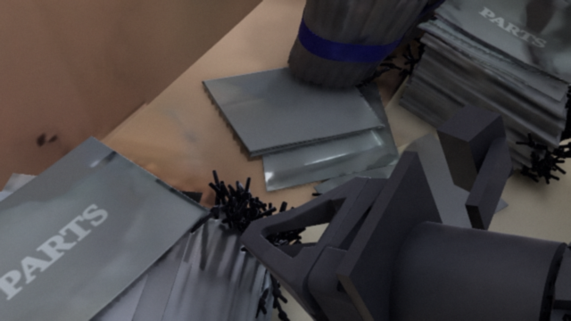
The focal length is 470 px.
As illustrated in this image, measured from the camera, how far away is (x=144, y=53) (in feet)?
1.90

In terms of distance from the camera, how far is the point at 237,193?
1.366 ft

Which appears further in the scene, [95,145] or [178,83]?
[178,83]

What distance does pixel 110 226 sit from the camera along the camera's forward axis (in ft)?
1.22

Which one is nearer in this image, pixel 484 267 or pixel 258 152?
pixel 484 267

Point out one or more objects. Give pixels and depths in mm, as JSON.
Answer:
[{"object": "flat grey bag", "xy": [346, 158], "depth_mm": 588}]

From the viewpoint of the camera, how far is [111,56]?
0.53 m

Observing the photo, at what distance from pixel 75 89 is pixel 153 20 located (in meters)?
0.13

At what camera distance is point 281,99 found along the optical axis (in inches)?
24.83

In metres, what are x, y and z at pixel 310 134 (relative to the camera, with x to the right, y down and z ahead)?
(0.032, -0.033, 0.592)

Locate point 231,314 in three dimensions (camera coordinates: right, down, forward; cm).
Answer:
(-4.4, 12.5, 38.0)

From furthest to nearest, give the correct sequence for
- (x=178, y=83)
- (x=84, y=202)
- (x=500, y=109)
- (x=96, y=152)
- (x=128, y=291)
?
(x=178, y=83) > (x=500, y=109) > (x=96, y=152) > (x=84, y=202) > (x=128, y=291)

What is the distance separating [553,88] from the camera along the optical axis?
1.693 ft

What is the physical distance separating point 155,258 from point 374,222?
9.01 inches

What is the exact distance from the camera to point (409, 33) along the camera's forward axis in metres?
0.67

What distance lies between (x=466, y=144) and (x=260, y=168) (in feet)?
1.19

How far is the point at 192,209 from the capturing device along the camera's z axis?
0.39m

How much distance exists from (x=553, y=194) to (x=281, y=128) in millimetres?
347
